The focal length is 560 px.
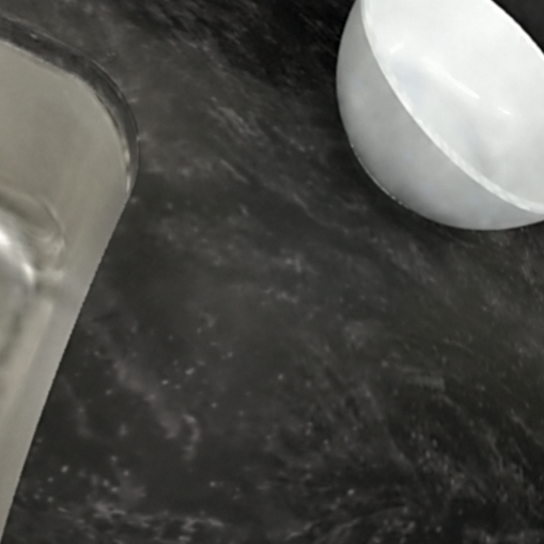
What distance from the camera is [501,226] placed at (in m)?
0.18

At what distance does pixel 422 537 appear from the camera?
16.5 centimetres

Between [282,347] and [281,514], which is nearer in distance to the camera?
[281,514]

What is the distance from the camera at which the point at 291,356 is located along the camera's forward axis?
0.17 metres

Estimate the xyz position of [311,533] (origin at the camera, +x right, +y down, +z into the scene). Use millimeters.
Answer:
(10, 75, 150)

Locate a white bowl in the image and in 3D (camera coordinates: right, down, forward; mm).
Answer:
[454,140], at (82, -59, 238)

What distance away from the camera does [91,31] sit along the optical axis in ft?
0.59

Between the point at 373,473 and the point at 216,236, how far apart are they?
0.291ft

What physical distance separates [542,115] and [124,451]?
0.716 feet

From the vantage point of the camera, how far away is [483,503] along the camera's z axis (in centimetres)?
18.0

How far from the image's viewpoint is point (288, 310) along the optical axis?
175 millimetres

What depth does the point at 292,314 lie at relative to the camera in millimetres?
175

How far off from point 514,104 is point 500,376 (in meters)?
0.13

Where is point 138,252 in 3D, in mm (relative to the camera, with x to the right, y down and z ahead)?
(-39, -5, 159)

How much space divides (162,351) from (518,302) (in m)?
0.16

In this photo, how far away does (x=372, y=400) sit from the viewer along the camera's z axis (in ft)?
0.58
